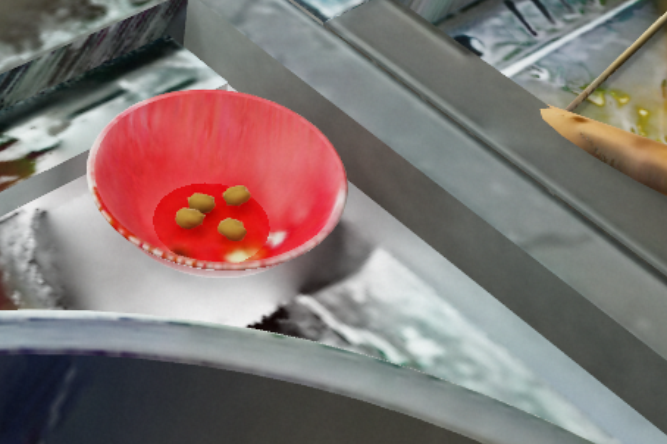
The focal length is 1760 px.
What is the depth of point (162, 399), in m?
0.864
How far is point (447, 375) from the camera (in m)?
0.942
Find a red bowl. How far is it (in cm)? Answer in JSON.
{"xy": [130, 181], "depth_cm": 101.7}
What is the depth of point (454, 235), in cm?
99.0
